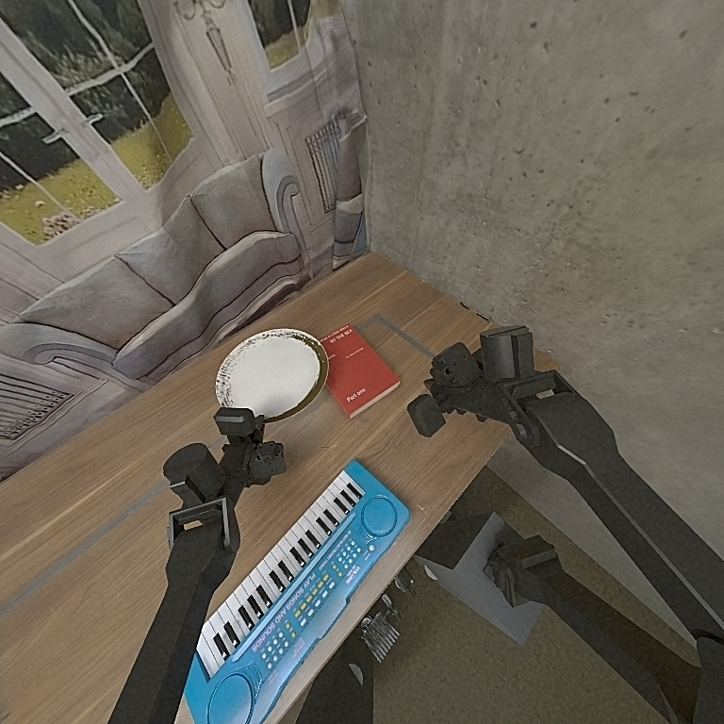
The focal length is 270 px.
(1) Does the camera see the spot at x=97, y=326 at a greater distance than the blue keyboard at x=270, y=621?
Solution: yep
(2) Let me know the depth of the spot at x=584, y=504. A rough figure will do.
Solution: 40 in
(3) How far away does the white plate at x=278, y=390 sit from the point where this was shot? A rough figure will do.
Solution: 25 in
